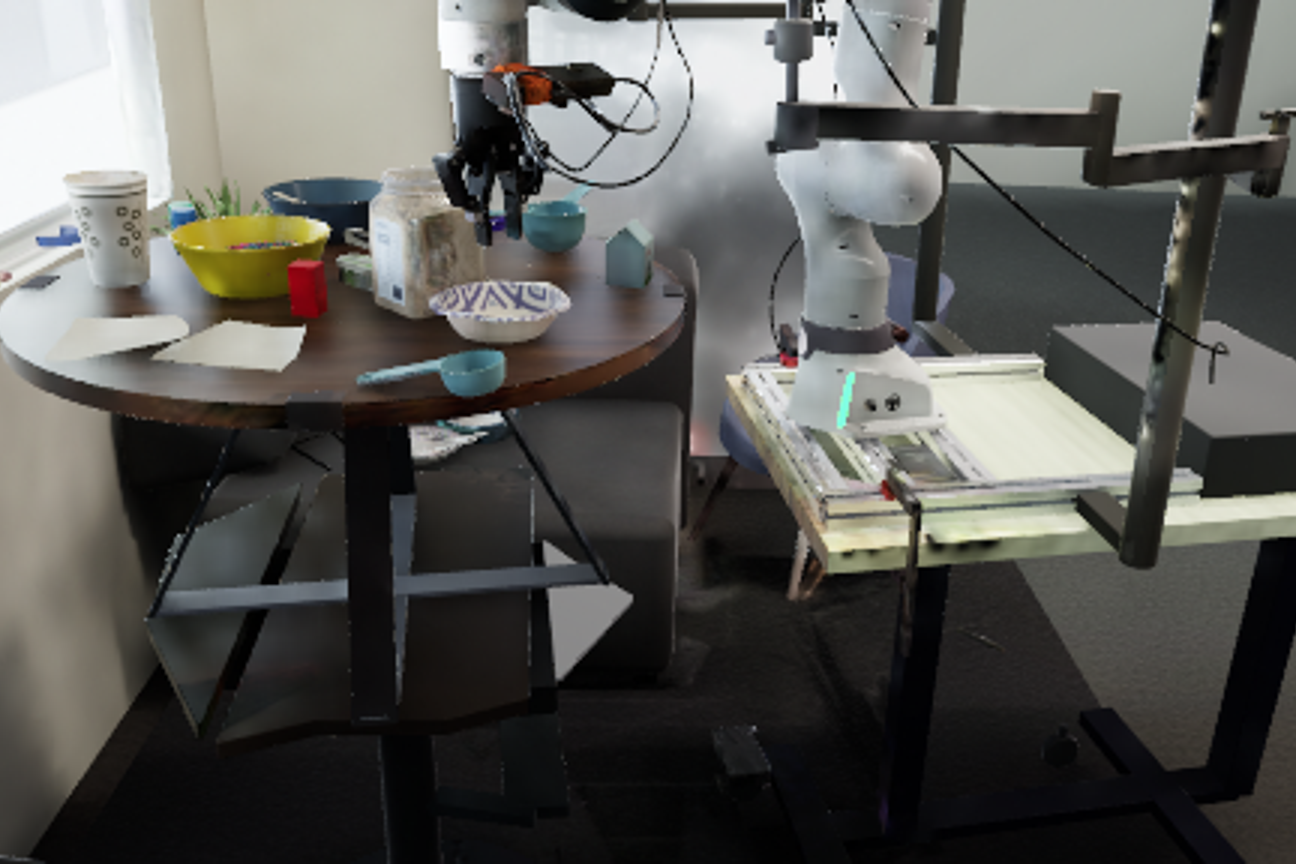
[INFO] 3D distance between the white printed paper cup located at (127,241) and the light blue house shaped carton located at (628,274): 0.6 meters
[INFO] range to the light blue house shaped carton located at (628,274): 1.5 meters
